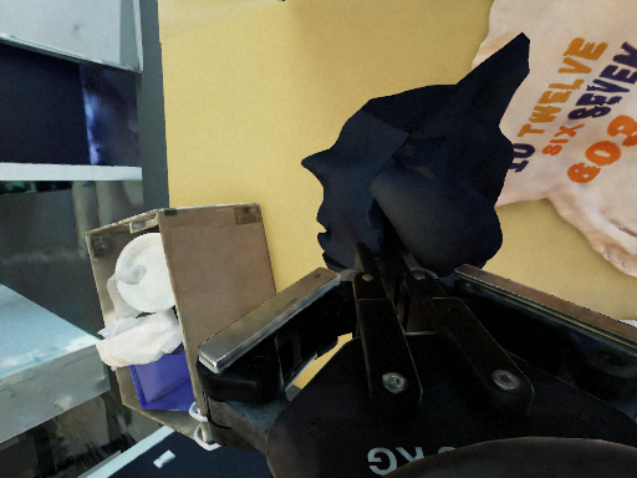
How much farther from the camera is the white plastic bag at (143, 350) than the dark cloth at (413, 169)? Answer in inches. 19.2
Please report the distance between the lens and the plastic packaging at (134, 276). Answer in inches. 27.1
Tell me the distance from the viewpoint to the spot at pixel (479, 173). Answer in inches. 8.2
